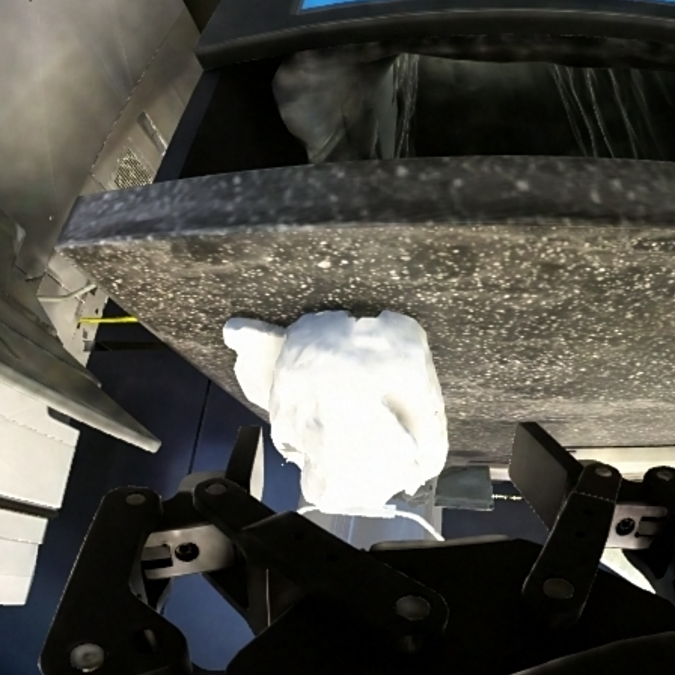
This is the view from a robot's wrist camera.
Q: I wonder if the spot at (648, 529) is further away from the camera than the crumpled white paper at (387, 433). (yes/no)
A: No.
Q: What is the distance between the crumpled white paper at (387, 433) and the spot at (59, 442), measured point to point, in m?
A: 0.571 m.
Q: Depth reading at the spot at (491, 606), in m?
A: 0.075 m.
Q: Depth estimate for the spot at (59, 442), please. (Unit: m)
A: 0.595 m.
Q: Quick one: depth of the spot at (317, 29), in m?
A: 0.269 m.
